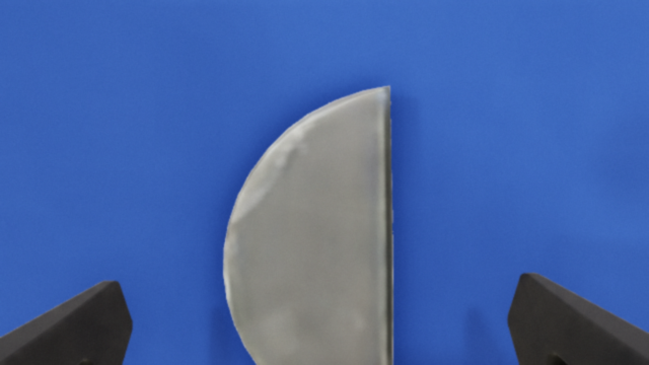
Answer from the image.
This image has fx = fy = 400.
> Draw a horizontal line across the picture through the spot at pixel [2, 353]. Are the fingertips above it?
Yes
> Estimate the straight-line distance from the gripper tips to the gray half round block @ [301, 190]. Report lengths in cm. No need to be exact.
Around 4 centimetres
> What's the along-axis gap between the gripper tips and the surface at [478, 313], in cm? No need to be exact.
Around 4 centimetres
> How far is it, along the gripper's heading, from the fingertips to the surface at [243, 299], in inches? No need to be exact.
Around 1 inch
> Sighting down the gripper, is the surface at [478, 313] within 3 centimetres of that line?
No
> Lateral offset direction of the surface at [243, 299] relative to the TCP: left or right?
Left
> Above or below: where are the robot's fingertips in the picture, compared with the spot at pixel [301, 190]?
Below
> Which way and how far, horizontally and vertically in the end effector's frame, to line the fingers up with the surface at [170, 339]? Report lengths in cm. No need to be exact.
Left by 5 centimetres, then down by 5 centimetres
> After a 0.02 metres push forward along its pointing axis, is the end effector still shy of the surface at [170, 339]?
Yes
